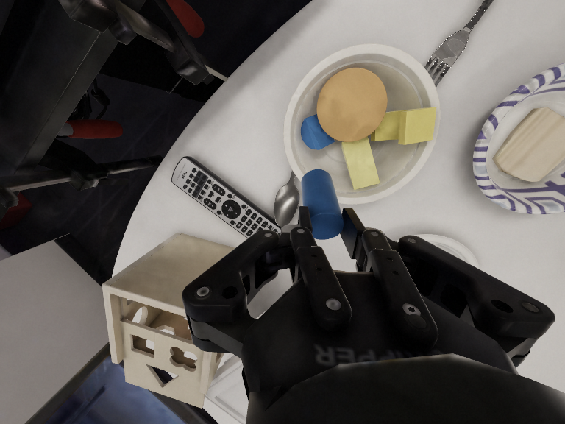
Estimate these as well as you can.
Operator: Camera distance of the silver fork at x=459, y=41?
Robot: 8.9 inches
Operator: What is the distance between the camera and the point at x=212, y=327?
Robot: 3.0 inches
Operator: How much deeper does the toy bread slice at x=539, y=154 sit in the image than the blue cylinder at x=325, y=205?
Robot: 3.4 inches
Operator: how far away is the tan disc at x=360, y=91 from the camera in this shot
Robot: 8.7 inches
